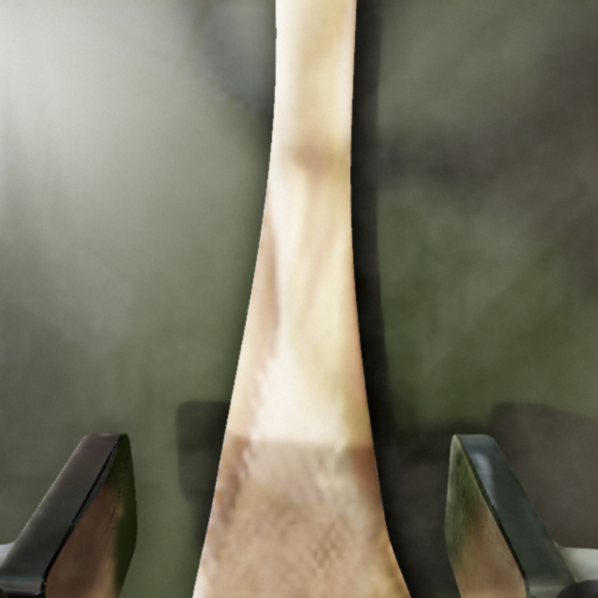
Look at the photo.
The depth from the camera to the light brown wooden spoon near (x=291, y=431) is 12 centimeters.
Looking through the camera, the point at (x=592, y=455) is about 13 centimeters away.
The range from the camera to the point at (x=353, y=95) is 12 centimeters.
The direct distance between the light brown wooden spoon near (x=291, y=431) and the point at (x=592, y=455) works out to 6 centimeters.
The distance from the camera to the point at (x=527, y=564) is 8 centimeters.
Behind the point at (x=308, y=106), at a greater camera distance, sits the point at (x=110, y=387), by 2 centimeters.
